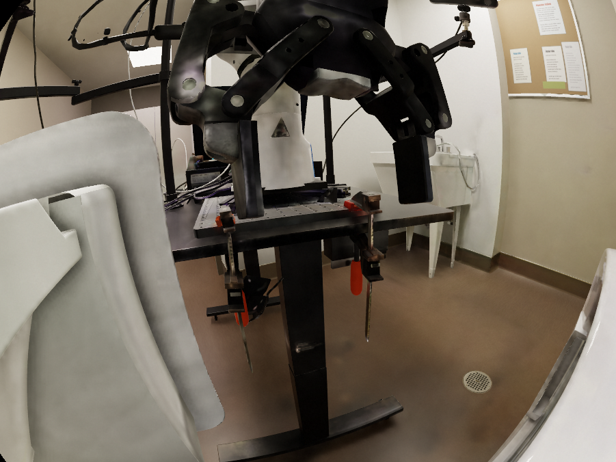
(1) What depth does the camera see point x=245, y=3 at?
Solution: 145mm.
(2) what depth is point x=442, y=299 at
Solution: Approximately 1467mm.
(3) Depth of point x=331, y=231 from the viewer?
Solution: Roughly 374mm from the viewpoint.
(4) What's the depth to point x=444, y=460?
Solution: The depth is 518mm.
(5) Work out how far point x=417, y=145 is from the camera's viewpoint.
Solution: I'd estimate 129mm.
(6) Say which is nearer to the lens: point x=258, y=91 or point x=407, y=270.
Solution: Point x=258, y=91 is closest.
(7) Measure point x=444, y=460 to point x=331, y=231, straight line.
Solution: Somewhere around 817mm.
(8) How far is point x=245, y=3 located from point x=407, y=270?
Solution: I get 1991mm.
